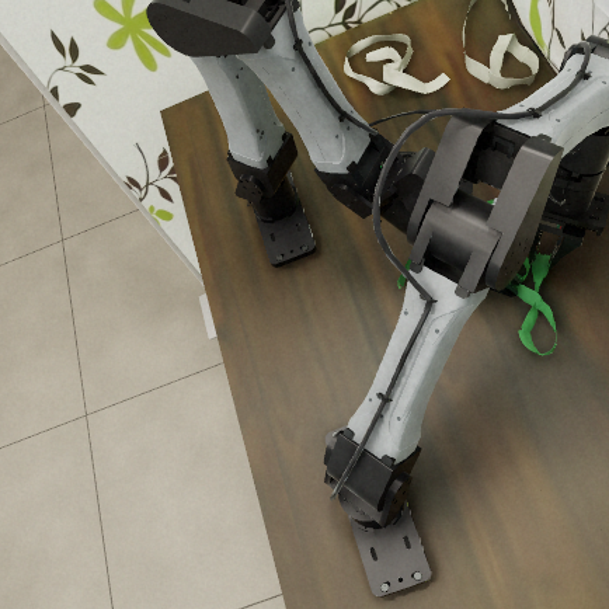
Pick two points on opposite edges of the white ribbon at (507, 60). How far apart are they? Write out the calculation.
Physical span ≈ 10.0 cm
Opposite edges: (467, 68), (535, 56)
Apparent span = √((535 − 467)² + (68 − 56)²) = 69 px
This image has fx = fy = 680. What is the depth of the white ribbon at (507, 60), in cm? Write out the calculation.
Distance = focal length × physical span / apparent span = 680 × 10.0 / 69 = 98.6 cm
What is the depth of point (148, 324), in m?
1.880
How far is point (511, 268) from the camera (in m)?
0.571
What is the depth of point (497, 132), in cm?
54.7
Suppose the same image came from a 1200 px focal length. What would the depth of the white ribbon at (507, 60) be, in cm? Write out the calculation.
Distance = focal length × physical span / apparent span = 1200 × 10.0 / 69 = 173.9 cm
